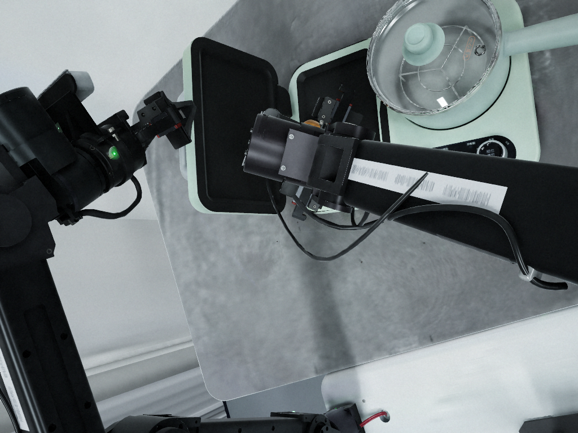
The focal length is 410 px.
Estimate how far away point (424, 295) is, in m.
0.624
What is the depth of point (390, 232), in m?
0.658
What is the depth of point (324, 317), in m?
0.723
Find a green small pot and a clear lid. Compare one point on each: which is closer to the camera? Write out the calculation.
Green small pot: at (473, 105), depth ≈ 49.6 cm
Clear lid: at (427, 39), depth ≈ 44.9 cm
Depths: 44.9 < 49.6
Closer: clear lid
